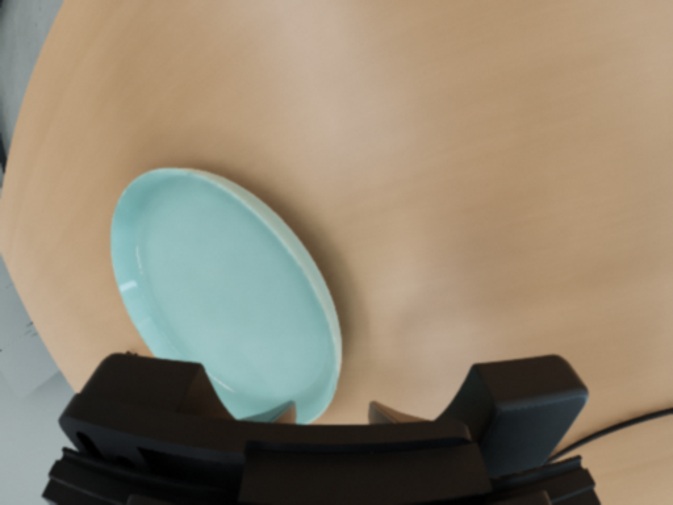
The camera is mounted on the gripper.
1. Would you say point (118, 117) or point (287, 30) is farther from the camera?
point (118, 117)
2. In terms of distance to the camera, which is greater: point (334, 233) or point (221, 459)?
point (334, 233)
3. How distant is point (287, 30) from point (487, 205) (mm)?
112 mm
